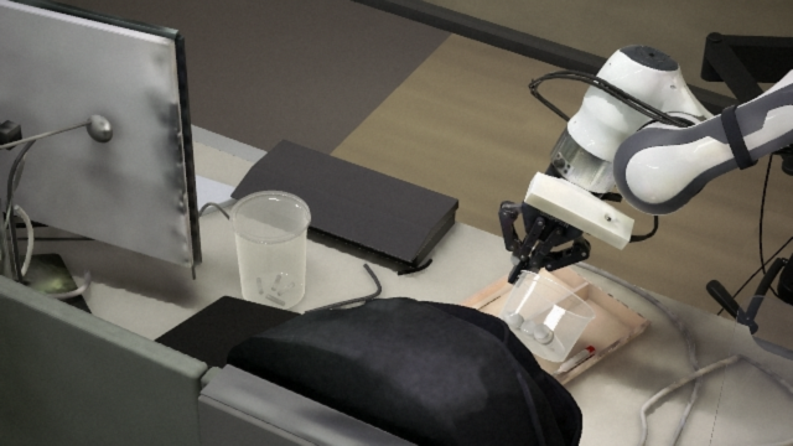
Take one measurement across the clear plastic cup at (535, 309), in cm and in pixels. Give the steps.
Physical size ≈ 10.4 cm
Edges: (510, 291), (576, 340)
Size in pixels = sqrt((576 - 510)^2 + (340 - 291)^2) = 82 px
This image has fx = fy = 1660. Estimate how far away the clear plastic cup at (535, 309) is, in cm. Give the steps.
Distance from the camera = focal length * physical size / size in pixels = 1660 * 10.4 / 82 = 210.5 cm
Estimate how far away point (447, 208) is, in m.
2.41
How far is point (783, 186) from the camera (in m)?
3.75
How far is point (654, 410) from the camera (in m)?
2.16
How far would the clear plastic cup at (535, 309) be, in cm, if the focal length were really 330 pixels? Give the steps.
Distance from the camera = focal length * physical size / size in pixels = 330 * 10.4 / 82 = 41.9 cm
